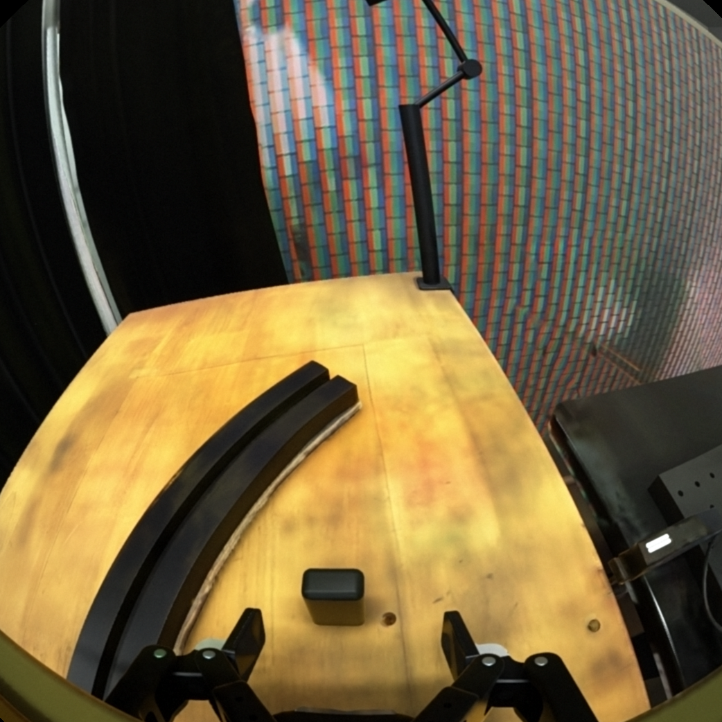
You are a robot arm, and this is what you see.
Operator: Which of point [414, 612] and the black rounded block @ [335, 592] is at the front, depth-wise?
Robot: The black rounded block @ [335, 592]
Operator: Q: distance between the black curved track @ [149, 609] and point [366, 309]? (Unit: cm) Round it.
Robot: Approx. 43cm
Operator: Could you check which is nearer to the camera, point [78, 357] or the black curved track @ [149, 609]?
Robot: The black curved track @ [149, 609]
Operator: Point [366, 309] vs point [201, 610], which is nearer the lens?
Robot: Point [201, 610]
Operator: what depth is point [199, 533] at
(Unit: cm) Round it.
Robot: Approx. 19cm
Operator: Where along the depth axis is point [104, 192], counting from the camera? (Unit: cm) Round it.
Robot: Approx. 47cm
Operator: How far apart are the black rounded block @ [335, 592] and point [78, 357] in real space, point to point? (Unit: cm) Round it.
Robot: Approx. 69cm
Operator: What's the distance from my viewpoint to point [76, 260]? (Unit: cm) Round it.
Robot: Approx. 49cm
